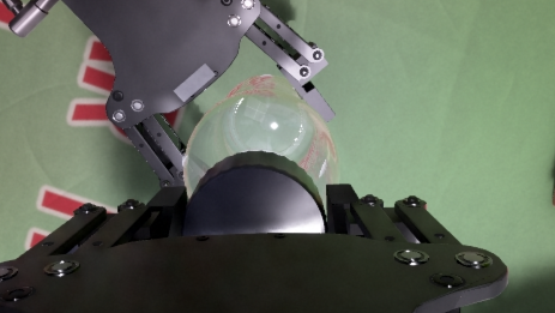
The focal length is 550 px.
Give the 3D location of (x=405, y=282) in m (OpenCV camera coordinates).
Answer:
(0.020, 0.020, 0.085)

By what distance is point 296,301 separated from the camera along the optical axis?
3.16 inches

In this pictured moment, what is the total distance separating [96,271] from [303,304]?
0.037 metres

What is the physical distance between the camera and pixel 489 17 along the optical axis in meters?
0.358

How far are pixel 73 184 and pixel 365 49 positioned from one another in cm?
21.8

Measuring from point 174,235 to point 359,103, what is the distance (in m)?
0.246

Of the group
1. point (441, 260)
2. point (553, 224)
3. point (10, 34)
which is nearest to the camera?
point (441, 260)

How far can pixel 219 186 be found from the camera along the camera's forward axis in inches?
5.72

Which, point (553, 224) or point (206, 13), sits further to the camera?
point (553, 224)

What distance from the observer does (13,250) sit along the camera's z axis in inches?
15.44

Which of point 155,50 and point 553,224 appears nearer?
point 155,50

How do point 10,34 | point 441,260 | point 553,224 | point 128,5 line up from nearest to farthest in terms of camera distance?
point 441,260
point 128,5
point 10,34
point 553,224

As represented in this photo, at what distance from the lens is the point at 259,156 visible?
154 millimetres

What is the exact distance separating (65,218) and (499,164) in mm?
304

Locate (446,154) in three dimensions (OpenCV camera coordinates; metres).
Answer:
(0.116, -0.002, 0.377)

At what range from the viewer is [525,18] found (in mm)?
358

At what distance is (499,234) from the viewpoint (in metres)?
0.389

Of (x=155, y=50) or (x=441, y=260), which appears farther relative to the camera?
(x=155, y=50)

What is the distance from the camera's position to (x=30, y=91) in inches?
14.51

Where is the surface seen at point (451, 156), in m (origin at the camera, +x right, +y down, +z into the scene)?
(0.119, 0.000, 0.377)

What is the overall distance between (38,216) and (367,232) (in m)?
0.329

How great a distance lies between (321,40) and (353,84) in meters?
0.036

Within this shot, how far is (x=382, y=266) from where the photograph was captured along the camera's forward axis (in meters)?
0.091
